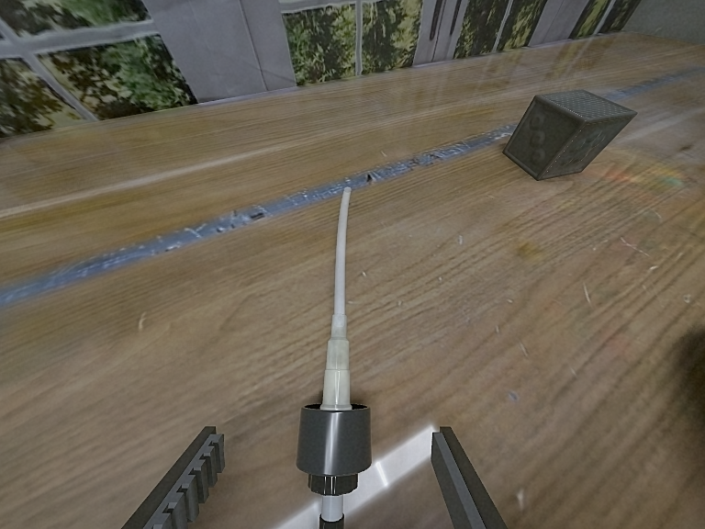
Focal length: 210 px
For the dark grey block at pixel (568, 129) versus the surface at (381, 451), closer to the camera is the surface at (381, 451).
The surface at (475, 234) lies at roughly 6.8 inches from the camera.
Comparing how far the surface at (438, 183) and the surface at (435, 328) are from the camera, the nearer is the surface at (435, 328).
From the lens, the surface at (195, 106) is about 12.3 inches away.
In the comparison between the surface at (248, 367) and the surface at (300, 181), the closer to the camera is the surface at (248, 367).
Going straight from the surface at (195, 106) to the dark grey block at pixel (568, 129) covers 17.5 inches.
